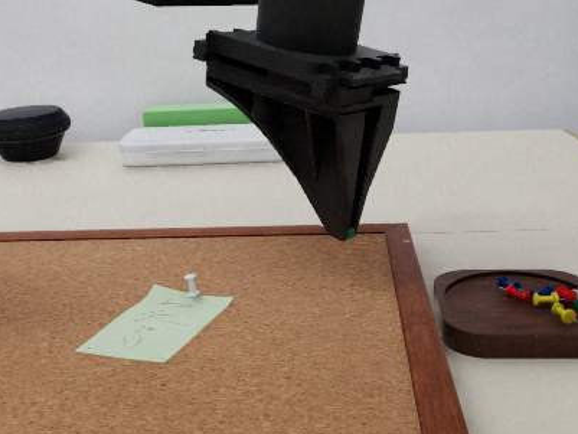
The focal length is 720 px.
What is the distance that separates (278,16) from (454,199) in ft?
1.054

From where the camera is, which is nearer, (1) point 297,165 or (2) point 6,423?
(2) point 6,423

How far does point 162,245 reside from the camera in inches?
20.27

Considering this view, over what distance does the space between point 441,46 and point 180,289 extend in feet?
1.982

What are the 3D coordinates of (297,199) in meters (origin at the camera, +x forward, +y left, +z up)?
(0.662, -0.008, 0.016)

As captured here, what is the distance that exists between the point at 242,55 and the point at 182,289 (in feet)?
0.475

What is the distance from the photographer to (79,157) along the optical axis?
86.9cm

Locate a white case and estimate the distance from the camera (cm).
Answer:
[188, 144], 79.4 cm

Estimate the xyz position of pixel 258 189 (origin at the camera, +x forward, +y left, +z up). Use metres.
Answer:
(0.701, 0.029, 0.026)

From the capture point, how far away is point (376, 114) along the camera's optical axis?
15.45 inches

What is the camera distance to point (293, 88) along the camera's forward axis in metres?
0.376

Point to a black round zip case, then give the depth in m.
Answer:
(48, 124), 0.837 m

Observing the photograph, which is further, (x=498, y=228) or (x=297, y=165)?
(x=498, y=228)

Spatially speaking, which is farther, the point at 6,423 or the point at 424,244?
the point at 424,244

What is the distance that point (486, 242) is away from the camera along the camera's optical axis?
1.744ft

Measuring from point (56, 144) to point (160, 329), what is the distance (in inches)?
21.48

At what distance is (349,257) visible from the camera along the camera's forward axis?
476 millimetres

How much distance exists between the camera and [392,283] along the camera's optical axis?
1.411 ft

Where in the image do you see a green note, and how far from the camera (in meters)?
[160, 323], 0.389 meters

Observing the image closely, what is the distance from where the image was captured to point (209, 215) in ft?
2.055
